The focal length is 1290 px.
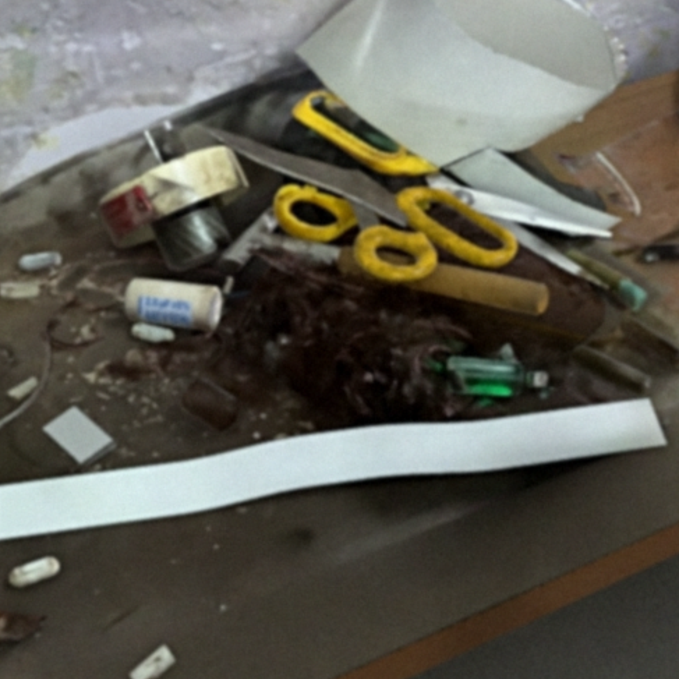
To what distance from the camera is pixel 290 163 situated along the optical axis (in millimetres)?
930

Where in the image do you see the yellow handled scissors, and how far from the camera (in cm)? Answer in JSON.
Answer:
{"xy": [324, 174], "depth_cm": 91.7}

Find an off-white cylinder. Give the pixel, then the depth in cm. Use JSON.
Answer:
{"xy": [166, 304], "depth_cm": 88.9}

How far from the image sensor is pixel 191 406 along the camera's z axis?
836 mm

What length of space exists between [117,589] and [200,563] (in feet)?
0.160

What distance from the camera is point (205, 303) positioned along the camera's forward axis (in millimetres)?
884

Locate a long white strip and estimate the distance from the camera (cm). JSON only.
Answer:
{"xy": [384, 452], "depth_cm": 80.8}

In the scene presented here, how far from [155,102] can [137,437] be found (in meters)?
0.285

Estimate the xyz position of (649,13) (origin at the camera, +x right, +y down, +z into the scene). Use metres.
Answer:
(0.280, -0.295, 1.153)

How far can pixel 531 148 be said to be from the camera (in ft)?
3.412

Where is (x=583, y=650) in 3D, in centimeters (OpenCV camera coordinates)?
(29.8, 38.1, 154.0)

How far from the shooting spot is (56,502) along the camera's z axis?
80.4cm

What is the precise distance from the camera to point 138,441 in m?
0.838

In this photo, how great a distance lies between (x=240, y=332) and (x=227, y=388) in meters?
0.046

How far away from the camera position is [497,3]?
920 millimetres

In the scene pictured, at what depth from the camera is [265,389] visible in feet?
2.836
